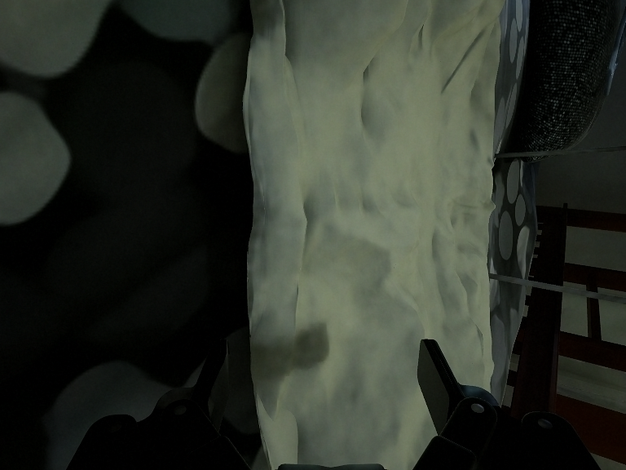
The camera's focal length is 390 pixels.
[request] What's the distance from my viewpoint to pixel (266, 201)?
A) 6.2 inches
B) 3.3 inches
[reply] A) 6.2 inches
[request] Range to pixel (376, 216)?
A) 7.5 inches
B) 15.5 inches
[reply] A) 7.5 inches
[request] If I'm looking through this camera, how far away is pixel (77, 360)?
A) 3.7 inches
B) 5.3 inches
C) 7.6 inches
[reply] C) 7.6 inches
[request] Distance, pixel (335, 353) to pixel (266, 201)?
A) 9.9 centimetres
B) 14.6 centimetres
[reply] A) 9.9 centimetres
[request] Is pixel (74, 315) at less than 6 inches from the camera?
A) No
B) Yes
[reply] A) No
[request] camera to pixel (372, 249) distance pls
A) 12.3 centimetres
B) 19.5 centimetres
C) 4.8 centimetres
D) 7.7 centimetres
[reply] B) 19.5 centimetres
